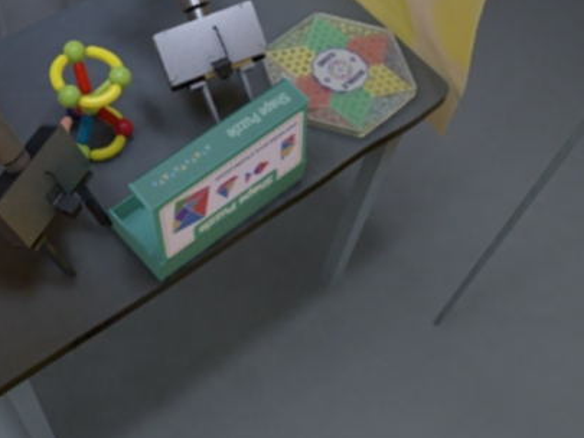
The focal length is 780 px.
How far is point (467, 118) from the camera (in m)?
2.373
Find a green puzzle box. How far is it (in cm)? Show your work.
Position in the image: (211, 169)
Opposite edges: (127, 244), (307, 113)
Apparent size = √((307 − 127)² + (244 − 113)²) = 223 px
Actual size ≈ 33.9 cm
Depth = focal length × actual size / apparent size = 780 × 33.9 / 223 = 118.6 cm
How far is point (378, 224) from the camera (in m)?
2.175
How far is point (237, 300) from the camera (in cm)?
203.6
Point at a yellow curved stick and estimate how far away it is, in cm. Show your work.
Position in the image: (104, 100)
Opposite edges: (82, 106), (121, 90)
Apparent size = √((121 − 82)² + (106 − 90)²) = 42 px
Actual size ≈ 6.4 cm
Depth = focal length × actual size / apparent size = 780 × 6.4 / 42 = 118.9 cm
